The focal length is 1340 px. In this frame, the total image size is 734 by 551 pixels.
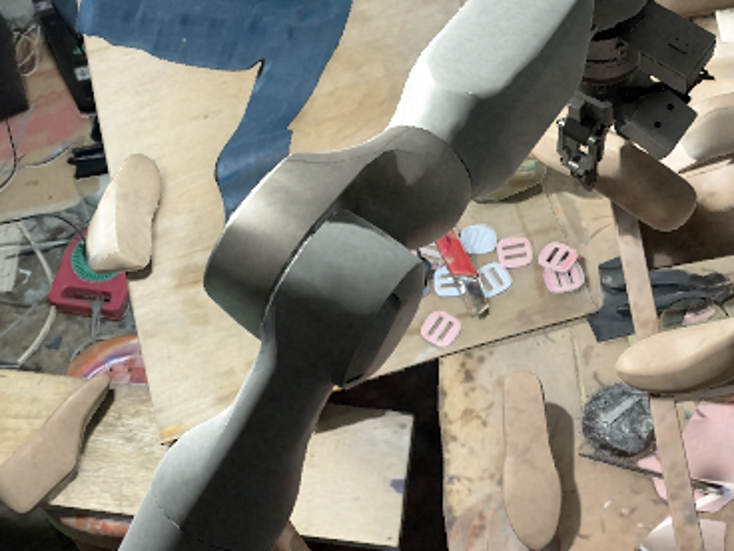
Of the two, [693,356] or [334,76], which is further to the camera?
[334,76]

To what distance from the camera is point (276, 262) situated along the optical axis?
74.0 centimetres

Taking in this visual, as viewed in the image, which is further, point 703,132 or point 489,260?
point 489,260

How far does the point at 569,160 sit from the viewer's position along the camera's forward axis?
1163 millimetres

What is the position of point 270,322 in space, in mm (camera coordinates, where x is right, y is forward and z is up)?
(-54, 747, -26)

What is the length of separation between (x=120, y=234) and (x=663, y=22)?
2.839 feet

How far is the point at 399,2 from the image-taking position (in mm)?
1860

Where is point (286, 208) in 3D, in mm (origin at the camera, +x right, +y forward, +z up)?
(-45, 752, 38)

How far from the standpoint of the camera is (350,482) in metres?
1.587

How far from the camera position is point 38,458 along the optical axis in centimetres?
162.0

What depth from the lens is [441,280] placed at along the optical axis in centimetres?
161.3

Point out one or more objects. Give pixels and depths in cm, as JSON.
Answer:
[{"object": "blue sheet", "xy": [150, 4], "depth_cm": 191.6}]

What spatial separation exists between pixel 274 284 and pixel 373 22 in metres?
1.162

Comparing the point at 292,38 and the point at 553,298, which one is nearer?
the point at 553,298

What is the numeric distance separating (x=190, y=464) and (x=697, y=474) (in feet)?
2.656

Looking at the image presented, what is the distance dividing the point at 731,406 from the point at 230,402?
1.890ft

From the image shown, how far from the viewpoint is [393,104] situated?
69.48 inches

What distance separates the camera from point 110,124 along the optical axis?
182.9 centimetres
